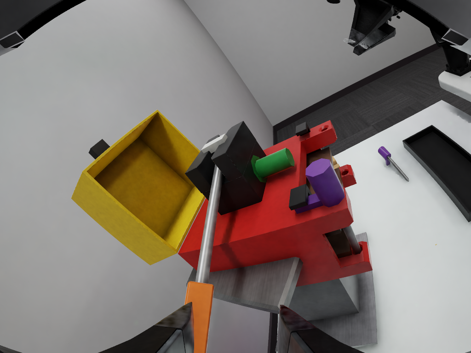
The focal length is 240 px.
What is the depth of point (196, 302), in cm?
12.6
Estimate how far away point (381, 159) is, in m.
0.46
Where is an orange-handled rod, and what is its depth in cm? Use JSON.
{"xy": [201, 297], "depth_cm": 12.8}
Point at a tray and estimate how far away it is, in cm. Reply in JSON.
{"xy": [436, 156], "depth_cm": 35.0}
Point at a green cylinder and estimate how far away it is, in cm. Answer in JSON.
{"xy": [267, 162], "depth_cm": 20.1}
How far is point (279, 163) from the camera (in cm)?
19.6
